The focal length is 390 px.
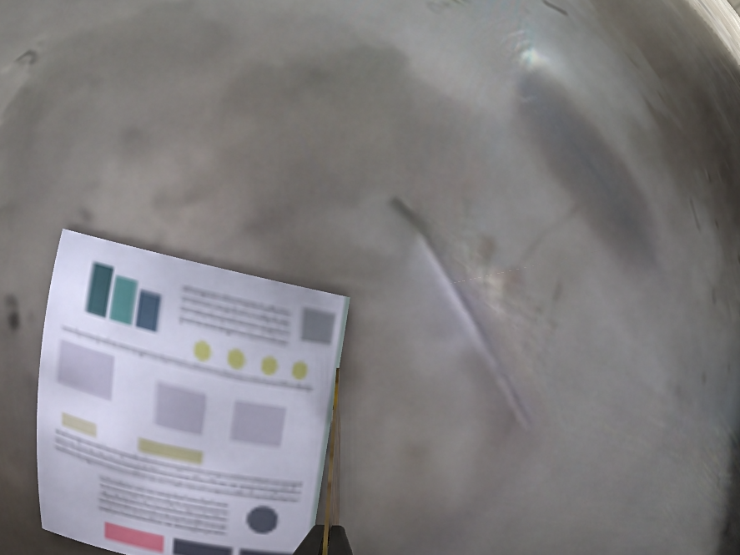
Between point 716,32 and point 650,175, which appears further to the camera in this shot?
point 716,32

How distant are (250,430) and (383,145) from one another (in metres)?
0.16

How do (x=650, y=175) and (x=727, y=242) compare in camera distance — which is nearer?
(x=650, y=175)

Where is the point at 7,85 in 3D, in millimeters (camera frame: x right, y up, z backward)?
(-221, 115, -145)

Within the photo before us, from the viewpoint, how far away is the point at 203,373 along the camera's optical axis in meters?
0.15

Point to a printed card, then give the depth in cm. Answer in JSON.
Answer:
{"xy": [158, 432], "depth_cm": 14.3}

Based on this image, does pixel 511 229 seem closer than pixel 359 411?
No

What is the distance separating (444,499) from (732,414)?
0.37 meters

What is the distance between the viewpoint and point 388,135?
21.1 cm

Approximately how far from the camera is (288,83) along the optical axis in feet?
0.66

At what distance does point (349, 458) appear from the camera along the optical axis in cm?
16.9

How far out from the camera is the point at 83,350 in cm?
13.9

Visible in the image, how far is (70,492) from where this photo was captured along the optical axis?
0.401 feet

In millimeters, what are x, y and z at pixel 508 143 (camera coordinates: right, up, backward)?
(92, 88, -239)

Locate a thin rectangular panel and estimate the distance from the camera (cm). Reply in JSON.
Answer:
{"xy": [335, 410], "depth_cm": 12.9}

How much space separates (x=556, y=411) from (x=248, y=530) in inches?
7.04

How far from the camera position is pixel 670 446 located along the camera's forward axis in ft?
0.78

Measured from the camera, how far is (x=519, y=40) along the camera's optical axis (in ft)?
0.90

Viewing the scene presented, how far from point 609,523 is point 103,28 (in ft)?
1.56
